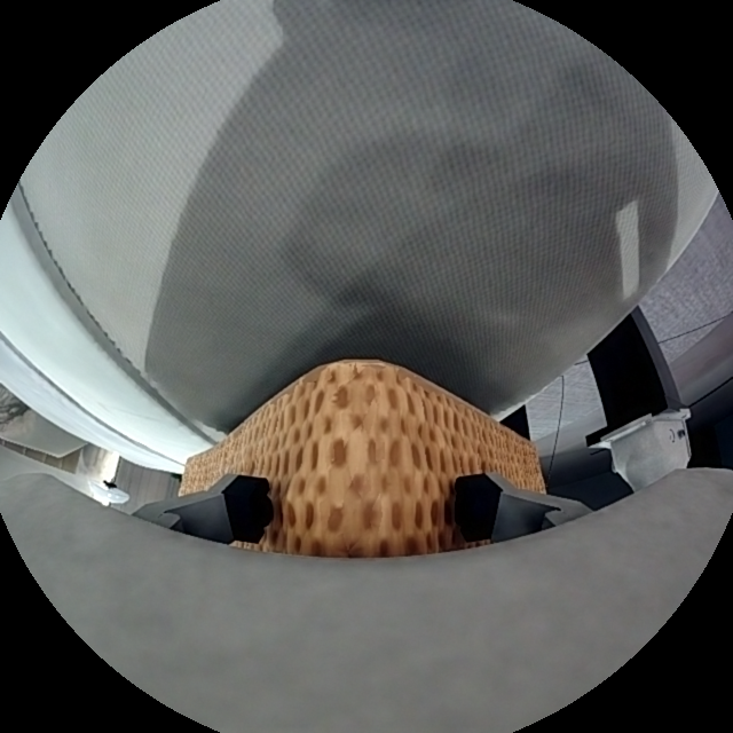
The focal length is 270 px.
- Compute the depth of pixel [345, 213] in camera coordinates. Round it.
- 9 cm
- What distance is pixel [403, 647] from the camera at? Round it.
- 2 cm
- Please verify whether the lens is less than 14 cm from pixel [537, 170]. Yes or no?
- Yes
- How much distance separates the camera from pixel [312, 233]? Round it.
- 10 cm
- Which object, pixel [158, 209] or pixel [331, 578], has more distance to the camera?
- Pixel [158, 209]
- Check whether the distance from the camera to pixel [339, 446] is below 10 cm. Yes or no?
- Yes
